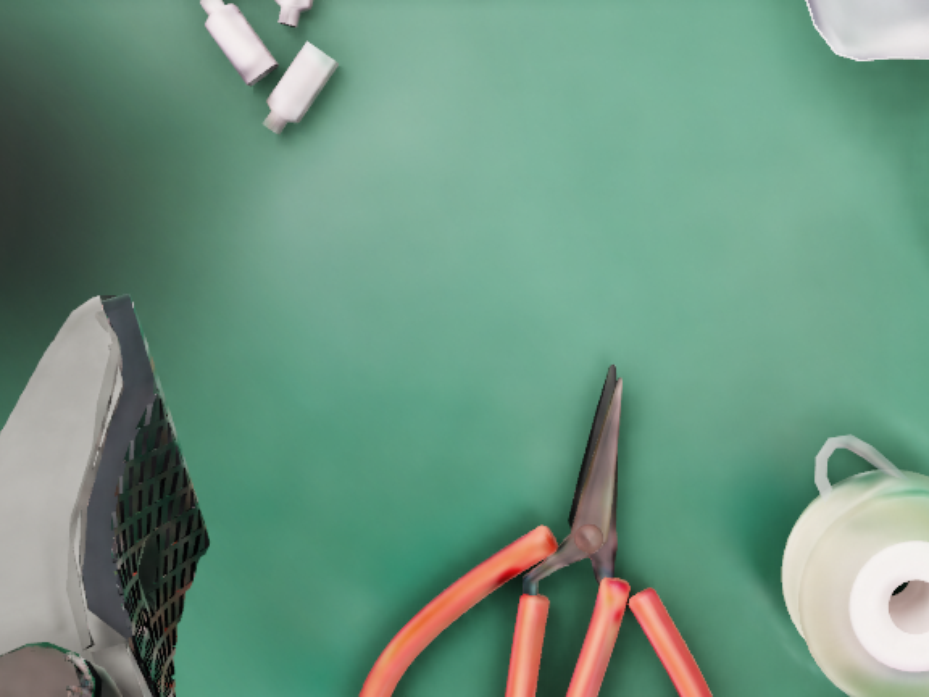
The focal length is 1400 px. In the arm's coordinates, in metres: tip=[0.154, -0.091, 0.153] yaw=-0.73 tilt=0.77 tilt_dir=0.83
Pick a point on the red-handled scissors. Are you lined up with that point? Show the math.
Red-handled scissors: at (591, 496)
Going straight down, the gripper lands at: (631, 269)
Error right in the image ≈ -0.008 m
Error up in the image ≈ -0.051 m
Image right, in the arm's axes = (cos(yaw), sin(yaw)) = (cos(-0.73), sin(-0.73)) = (0.745, -0.667)
Image up, in the arm's axes = (-sin(yaw), cos(yaw)) = (0.667, 0.745)
Move = error right × image right + error up × image up = -0.008 × (0.745, -0.667) + (-0.051) × (0.667, 0.745) = (-0.040, -0.033) m
Target = tip + move = (0.154, -0.091) + (-0.040, -0.033) = (0.114, -0.124) m
Length of the move = √((-0.040)² + (-0.033)²) = 0.052 m
Lined up (within 0.02 m)? 0.052 ≥ 0.02, so no
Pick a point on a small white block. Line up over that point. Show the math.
Small white block: at (312, 81)
Going straight down, the gripper lands at: (631, 269)
Error right in the image ≈ -0.071 m
Error up in the image ≈ 0.040 m
Image right, in the arm's axes = (cos(yaw), sin(yaw)) = (cos(-0.73), sin(-0.73)) = (0.745, -0.667)
Image up, in the arm's axes = (-sin(yaw), cos(yaw)) = (0.667, 0.745)
Move = error right × image right + error up × image up = -0.071 × (0.745, -0.667) + 0.040 × (0.667, 0.745) = (-0.026, 0.077) m
Target = tip + move = (0.154, -0.091) + (-0.026, 0.077) = (0.128, -0.014) m
Length of the move = √((-0.026)² + 0.077²) = 0.081 m
Lined up before the move (within 0.02 m)? 0.081 ≥ 0.02, so no
